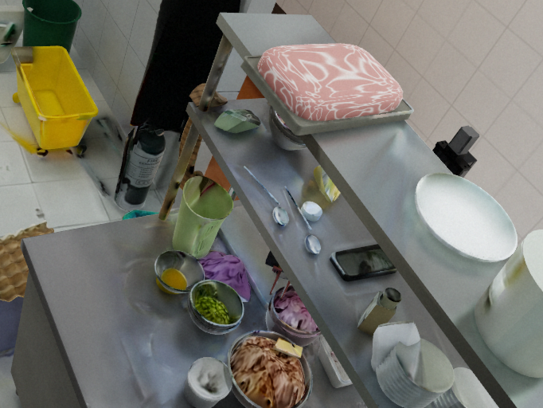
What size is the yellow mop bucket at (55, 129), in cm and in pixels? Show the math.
Real span ≈ 56.9 cm
Edge pixels: (29, 46), (73, 146)
Span in the image = √((73 − 29)² + (146 − 46)²) = 109 px
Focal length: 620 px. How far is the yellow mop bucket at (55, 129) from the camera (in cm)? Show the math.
Distance from the camera = focal length × real span / span in the image = 620 × 56.9 / 109 = 323.7 cm
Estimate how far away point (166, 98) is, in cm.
267.8
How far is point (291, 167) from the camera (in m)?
1.647
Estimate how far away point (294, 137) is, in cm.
160.6
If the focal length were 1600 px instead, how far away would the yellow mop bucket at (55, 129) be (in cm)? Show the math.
Distance from the camera = focal length × real span / span in the image = 1600 × 56.9 / 109 = 835.2 cm
